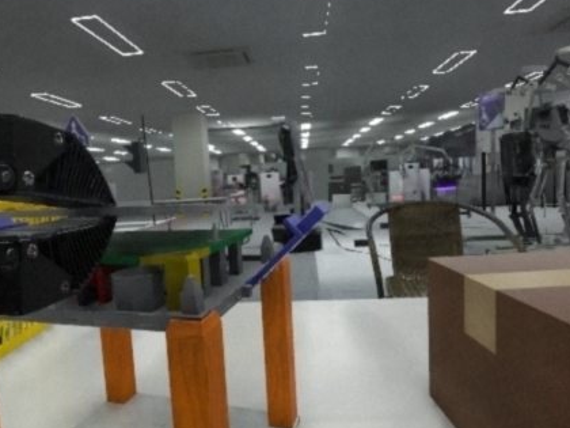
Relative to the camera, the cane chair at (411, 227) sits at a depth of 1.888 metres.
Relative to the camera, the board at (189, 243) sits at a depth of 0.224 metres.
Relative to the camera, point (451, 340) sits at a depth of 0.306 metres.
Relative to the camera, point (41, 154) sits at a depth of 0.131 metres.
